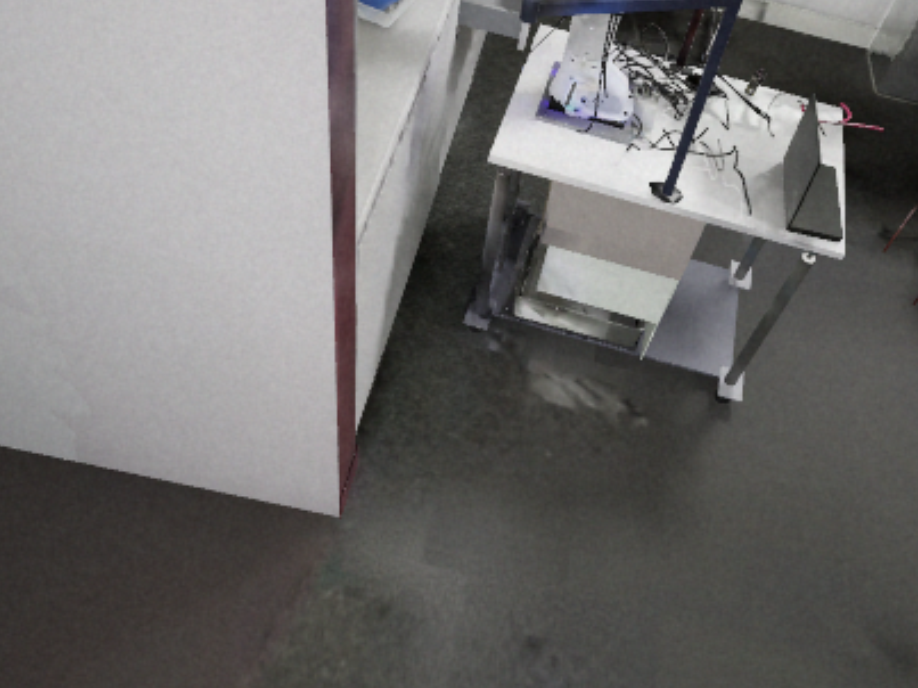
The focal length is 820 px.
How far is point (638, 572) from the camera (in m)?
2.21
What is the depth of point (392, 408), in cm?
238.2
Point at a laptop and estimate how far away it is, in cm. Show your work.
Position in the image: (802, 187)
Opposite edges: (802, 114), (815, 236)
Apparent size = √((815 - 802)² + (236 - 114)²) = 123 px
Real size ≈ 31.6 cm
Depth = focal length × real size / apparent size = 820 × 31.6 / 123 = 210.7 cm
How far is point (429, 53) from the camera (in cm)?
195.5
